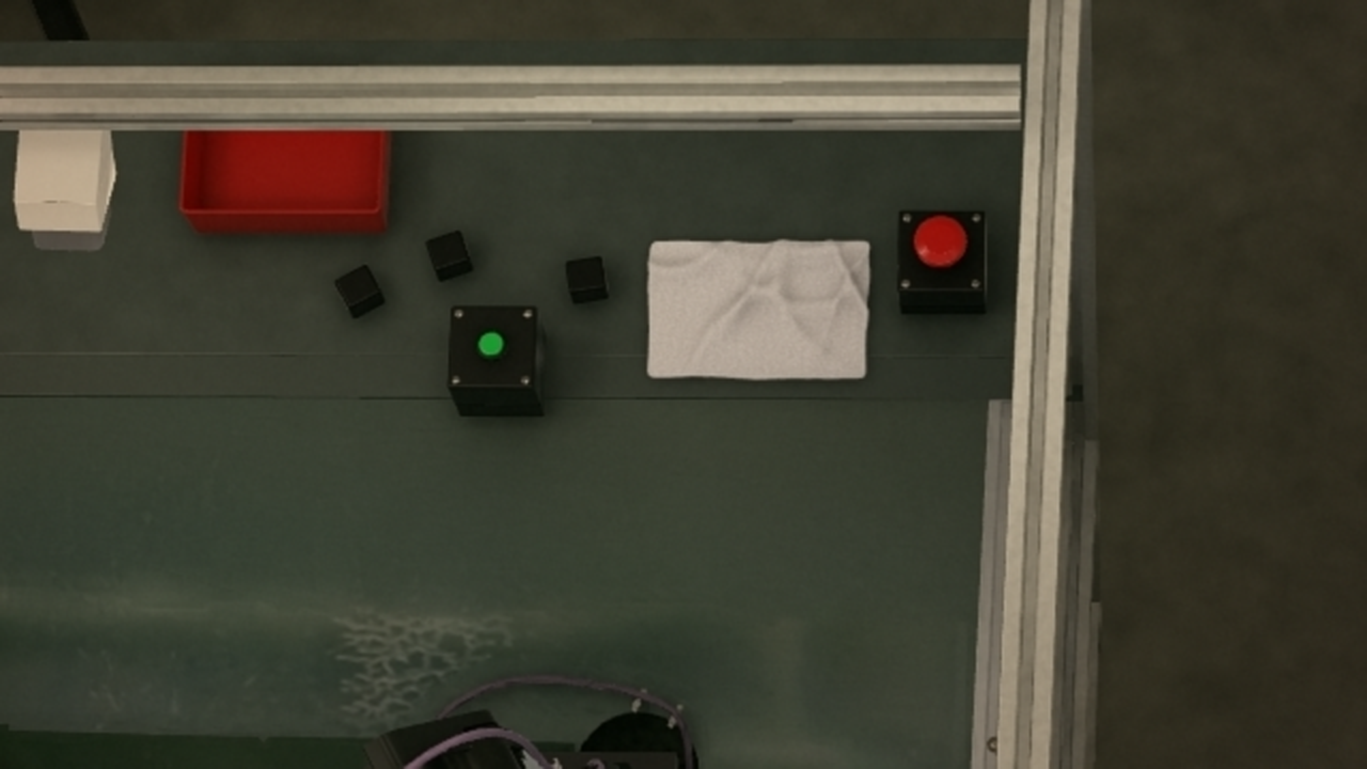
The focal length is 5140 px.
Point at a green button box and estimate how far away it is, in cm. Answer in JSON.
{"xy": [494, 372], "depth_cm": 396.8}
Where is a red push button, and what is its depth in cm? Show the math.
Location: (945, 276)
Edges: (941, 209), (941, 314)
Size in the image = 314 - 209 = 105 px
Actual size ≈ 8.4 cm
Depth = focal length * actual size / size in the image = 5140 * 8.4 / 105 = 411.2 cm
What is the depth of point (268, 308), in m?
4.081
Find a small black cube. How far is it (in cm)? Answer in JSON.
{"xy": [449, 255], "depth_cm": 405.0}
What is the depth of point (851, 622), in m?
3.967
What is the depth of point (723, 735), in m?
3.948
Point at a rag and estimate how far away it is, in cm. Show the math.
Location: (699, 330)
Edges: (649, 309), (866, 309)
Size in the image = 866 - 649 = 217 px
Actual size ≈ 17.1 cm
Depth = focal length * actual size / size in the image = 5140 * 17.1 / 217 = 405.0 cm
